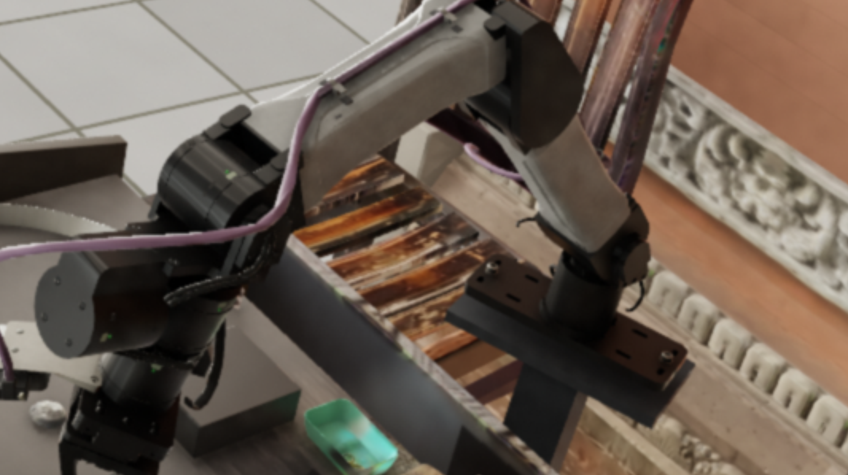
- Actual length of the green plastic container, please. Use metres.
- 0.08 meters
- Distance of the green plastic container @ (358, 437) relative to the thin silver metal strip @ (58, 223) (metres)?
- 0.34 meters
